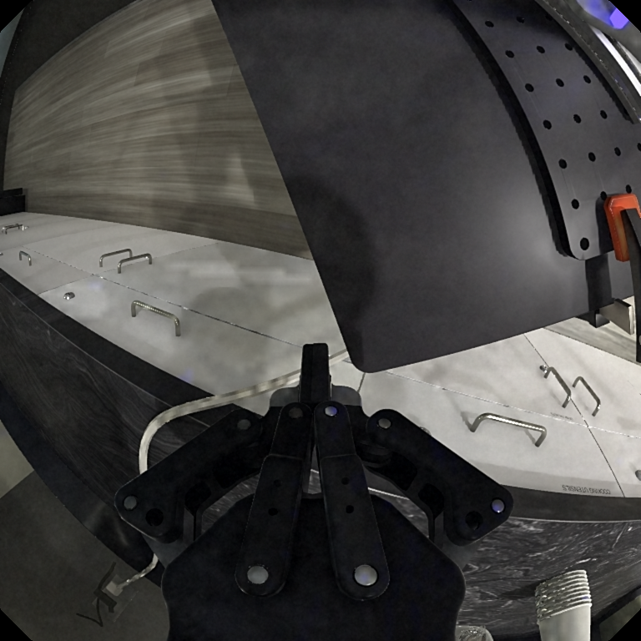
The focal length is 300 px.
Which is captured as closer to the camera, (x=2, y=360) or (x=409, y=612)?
(x=409, y=612)

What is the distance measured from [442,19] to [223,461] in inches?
11.02

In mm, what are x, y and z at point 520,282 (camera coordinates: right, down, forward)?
(130, -25, 162)

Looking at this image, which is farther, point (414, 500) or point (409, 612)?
point (414, 500)

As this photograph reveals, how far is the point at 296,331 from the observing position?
46.6 centimetres

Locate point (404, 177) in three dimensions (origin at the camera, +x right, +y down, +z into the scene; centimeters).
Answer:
(5.2, -8.8, 16.3)

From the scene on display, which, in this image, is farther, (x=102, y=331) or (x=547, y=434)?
(x=102, y=331)

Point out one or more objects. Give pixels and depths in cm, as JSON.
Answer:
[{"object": "white power cord", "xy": [187, 409], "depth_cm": 23.6}, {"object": "door", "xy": [623, 365], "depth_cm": 63.3}]

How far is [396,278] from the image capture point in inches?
7.37

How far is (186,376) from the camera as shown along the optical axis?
313 mm

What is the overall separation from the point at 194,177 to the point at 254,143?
30.5 centimetres

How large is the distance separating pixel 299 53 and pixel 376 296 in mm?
184

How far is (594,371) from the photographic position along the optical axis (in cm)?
53.2

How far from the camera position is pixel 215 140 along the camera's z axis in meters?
0.965

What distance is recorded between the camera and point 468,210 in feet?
0.519

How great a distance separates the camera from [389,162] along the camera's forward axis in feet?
0.534

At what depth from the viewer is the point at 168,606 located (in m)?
0.044

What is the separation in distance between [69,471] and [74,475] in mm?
27
